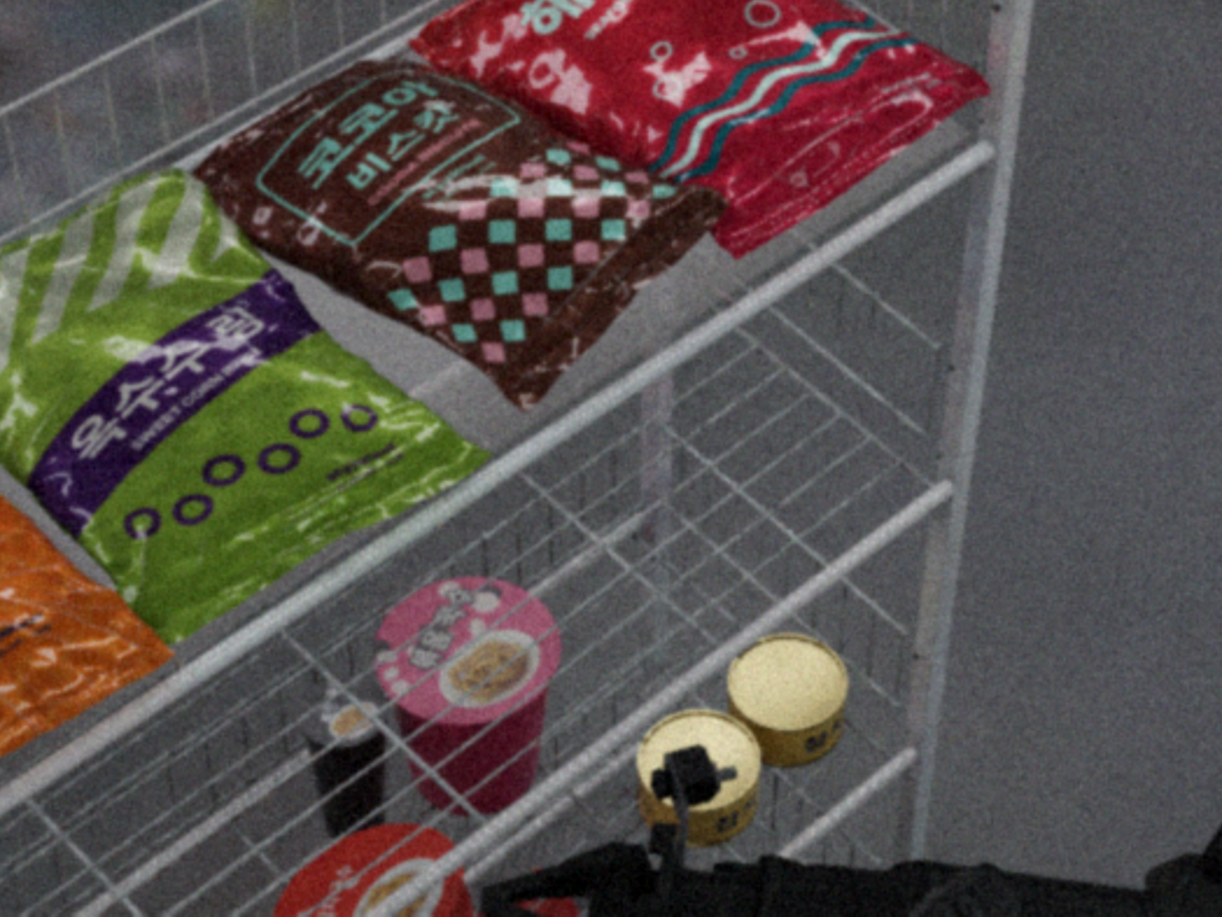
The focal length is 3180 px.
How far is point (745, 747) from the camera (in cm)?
195.0
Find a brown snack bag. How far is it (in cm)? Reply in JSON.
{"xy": [360, 211], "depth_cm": 149.5}
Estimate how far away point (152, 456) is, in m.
1.402
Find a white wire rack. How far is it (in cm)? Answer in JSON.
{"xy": [640, 334], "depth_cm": 150.8}
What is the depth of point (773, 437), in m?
2.605
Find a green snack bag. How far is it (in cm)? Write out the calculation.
Pixel: (208, 344)
Opposite edges: (51, 517), (293, 282)
Apparent size = √((293 - 51)² + (517 - 282)²) = 337 px
Physical size ≈ 16.1 cm
Depth = focal length · physical size / apparent size = 3180 · 16.1 / 337 = 151.9 cm
